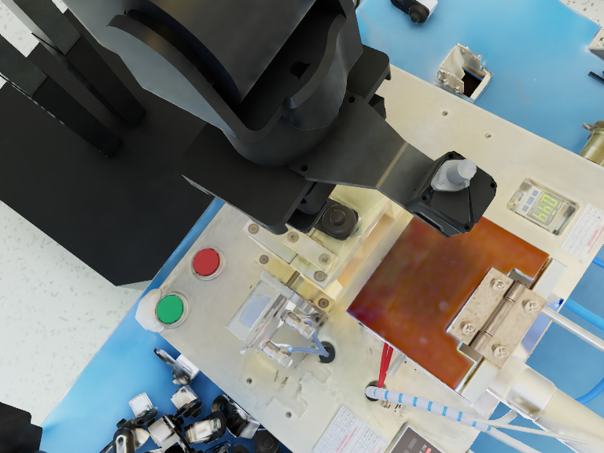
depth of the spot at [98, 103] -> Roughly 1.279 m
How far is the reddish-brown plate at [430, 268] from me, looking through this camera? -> Roughly 0.346 m
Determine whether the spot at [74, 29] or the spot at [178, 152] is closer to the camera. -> The spot at [74, 29]
